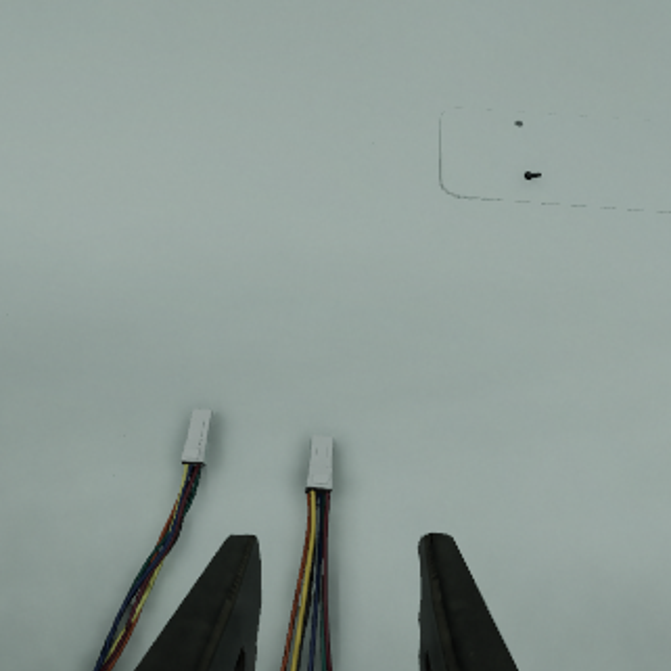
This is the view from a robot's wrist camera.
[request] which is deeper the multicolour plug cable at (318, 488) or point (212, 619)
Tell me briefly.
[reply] The multicolour plug cable at (318, 488) is deeper.
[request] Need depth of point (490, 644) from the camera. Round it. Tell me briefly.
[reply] Depth: 7 cm.
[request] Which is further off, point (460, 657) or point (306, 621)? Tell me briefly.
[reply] Point (306, 621) is the farther one.
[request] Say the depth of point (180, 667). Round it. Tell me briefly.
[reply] 7 cm.
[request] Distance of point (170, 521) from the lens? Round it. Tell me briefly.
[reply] Approximately 21 cm.
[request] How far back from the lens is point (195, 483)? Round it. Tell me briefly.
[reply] Somewhere near 22 cm.
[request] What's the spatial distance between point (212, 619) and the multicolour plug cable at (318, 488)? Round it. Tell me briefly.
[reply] Somewhere around 13 cm.
